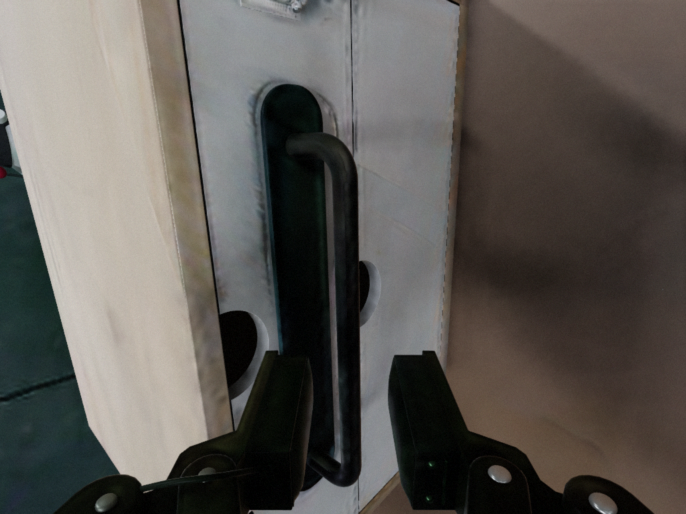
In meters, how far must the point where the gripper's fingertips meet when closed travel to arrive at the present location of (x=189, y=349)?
0.062

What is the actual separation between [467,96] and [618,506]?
243mm

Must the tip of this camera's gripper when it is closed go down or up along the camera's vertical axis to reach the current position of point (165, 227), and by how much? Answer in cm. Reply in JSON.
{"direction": "up", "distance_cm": 5.4}

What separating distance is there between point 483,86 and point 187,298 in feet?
0.734

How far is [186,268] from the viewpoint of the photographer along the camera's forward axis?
0.456 feet

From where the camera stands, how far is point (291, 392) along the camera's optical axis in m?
0.119

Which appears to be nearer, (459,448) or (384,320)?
(459,448)

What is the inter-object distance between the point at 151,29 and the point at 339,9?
0.284 feet

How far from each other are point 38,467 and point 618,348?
2.960ft

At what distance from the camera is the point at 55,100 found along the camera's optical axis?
0.194 metres

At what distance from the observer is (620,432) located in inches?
9.66

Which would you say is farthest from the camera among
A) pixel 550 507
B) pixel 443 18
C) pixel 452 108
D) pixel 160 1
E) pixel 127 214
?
pixel 452 108

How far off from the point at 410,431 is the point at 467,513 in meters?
0.028

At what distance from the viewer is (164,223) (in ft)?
0.452

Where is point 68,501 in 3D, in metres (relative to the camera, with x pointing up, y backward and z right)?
(-0.050, -0.079, -0.056)

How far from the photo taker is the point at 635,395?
23.5 cm

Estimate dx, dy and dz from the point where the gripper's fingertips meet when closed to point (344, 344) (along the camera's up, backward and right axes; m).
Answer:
(0.007, -0.018, -0.002)

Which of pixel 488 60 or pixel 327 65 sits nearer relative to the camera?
pixel 327 65

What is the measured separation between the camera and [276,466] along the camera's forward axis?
0.321 ft

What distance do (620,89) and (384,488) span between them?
294 millimetres

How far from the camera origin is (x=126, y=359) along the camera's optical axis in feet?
0.709

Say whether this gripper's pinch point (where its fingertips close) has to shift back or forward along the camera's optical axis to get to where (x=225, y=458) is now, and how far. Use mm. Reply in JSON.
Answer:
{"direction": "back", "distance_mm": 56}

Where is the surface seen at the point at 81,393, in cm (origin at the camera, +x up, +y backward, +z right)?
(-12.4, -35.3, -23.7)

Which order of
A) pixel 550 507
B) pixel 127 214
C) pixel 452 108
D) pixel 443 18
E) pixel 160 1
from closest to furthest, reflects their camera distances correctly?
pixel 550 507, pixel 160 1, pixel 127 214, pixel 443 18, pixel 452 108

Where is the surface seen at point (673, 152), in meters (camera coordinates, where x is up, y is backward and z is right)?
(0.053, -0.197, 0.168)

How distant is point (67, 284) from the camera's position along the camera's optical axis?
0.913 ft

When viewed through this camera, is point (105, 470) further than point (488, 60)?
Yes
